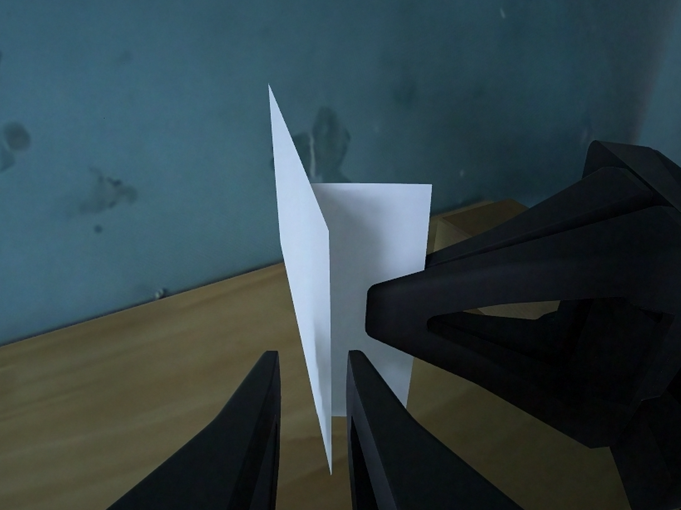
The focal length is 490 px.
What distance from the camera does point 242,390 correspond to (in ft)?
0.278

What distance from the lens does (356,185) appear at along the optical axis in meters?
0.104

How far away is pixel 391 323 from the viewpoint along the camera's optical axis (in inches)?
4.65

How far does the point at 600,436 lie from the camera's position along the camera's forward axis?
115 millimetres

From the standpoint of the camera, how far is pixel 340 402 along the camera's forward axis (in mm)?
140

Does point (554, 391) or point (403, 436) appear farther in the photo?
point (554, 391)

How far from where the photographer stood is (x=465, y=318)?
0.426ft

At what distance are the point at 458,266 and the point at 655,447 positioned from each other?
0.070 meters

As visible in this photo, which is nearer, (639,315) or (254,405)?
(254,405)

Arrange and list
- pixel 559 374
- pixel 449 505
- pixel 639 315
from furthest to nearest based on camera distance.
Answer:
pixel 559 374, pixel 639 315, pixel 449 505

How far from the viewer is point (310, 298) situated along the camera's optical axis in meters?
0.126

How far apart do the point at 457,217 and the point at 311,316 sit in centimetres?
25.7

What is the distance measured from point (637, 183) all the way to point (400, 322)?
0.072 meters

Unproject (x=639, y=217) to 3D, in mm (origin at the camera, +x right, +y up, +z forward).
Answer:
(70, 8, 99)

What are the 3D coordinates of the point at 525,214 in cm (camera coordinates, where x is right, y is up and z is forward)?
(4.7, 1.0, 11.8)

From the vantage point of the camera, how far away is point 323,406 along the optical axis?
0.124 metres
